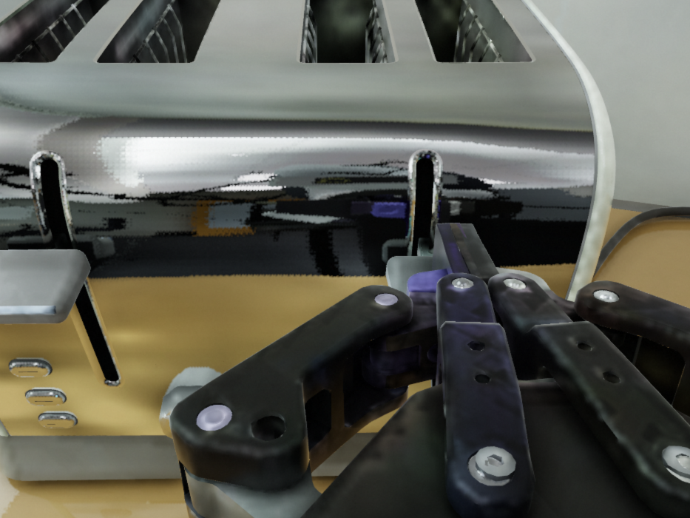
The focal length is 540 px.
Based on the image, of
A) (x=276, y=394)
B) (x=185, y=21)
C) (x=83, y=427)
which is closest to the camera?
(x=276, y=394)

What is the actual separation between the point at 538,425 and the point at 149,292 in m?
0.148

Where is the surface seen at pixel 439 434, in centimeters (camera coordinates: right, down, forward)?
(1.5, 2.8, 8.7)

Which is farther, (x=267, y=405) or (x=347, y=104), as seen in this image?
(x=347, y=104)

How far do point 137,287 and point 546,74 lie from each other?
163 millimetres

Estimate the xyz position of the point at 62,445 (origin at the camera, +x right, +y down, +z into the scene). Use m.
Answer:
(-0.130, 0.086, 0.249)

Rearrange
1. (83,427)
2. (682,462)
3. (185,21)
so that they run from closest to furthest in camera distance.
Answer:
(682,462)
(83,427)
(185,21)

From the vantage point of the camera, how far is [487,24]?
0.265 metres

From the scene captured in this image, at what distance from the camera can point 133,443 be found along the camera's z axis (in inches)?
9.81

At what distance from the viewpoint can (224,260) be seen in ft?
0.615

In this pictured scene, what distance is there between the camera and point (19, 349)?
0.211 m

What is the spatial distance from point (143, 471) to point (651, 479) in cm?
24.1

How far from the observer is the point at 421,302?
13.0cm

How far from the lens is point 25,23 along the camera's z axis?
24.6 centimetres

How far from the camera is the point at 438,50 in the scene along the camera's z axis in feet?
1.097

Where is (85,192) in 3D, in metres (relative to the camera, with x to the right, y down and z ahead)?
(-0.084, -0.021, 0.176)

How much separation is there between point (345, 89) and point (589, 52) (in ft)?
0.995

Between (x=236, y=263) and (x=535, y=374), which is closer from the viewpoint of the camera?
(x=535, y=374)

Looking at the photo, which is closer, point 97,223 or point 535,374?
point 535,374

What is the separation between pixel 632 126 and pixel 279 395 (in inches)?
17.31

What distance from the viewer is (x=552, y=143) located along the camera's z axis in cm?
18.0

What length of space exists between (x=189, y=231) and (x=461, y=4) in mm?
226

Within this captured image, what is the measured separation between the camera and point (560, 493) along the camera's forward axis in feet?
0.251
